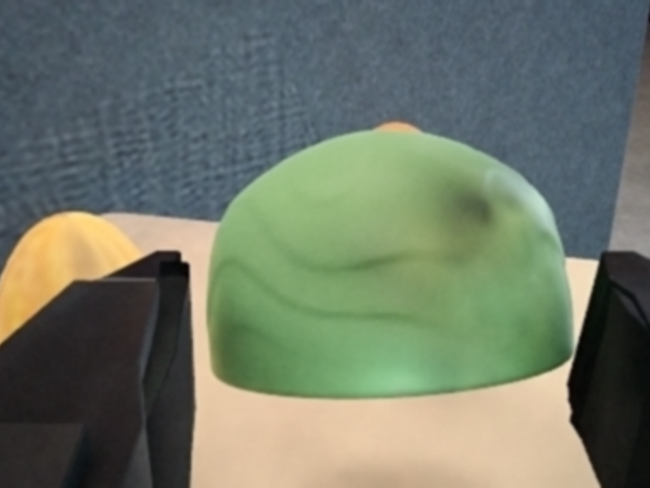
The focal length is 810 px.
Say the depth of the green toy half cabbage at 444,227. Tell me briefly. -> 9.1 cm.
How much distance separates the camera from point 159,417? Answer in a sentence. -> It's 7.3 cm away.
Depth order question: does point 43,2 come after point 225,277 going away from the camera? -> Yes
